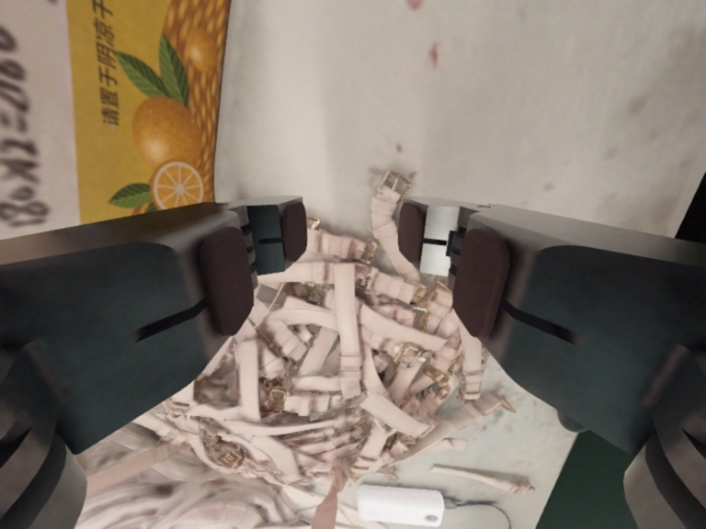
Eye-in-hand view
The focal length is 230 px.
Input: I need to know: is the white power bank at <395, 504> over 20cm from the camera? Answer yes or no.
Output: yes
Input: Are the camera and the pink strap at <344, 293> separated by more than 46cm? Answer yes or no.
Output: no
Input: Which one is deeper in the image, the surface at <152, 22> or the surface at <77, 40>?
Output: That would be the surface at <152, 22>.
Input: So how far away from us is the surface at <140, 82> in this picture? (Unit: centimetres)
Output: Around 14.6cm.
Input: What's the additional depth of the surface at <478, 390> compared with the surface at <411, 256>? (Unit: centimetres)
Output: By about 15.2cm.
